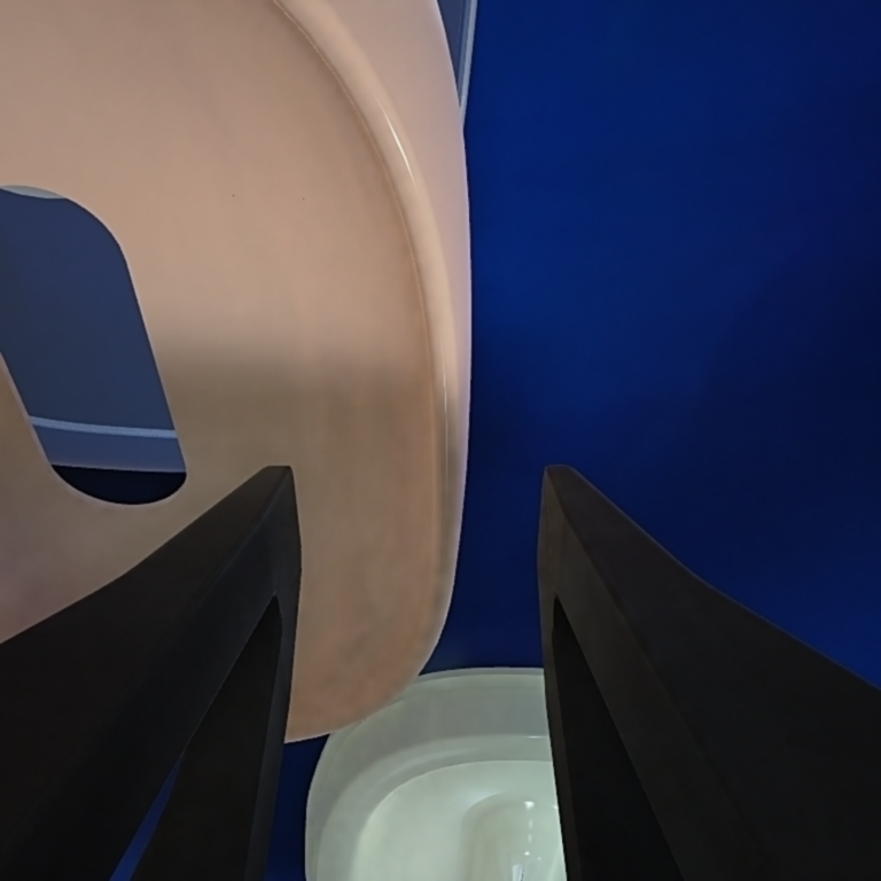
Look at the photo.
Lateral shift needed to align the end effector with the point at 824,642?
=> Roughly 7.8 cm to the right.
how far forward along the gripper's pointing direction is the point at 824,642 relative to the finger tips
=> 4.7 cm in the pointing direction.
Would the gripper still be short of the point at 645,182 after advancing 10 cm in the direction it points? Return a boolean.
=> false
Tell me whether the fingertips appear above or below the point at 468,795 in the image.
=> The fingertips appear above the point at 468,795 in the image.
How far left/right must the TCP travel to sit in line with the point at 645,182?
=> That's 3.1 cm to the right.
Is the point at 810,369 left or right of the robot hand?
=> Right, judging by the image.
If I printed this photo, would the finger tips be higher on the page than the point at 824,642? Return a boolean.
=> True.
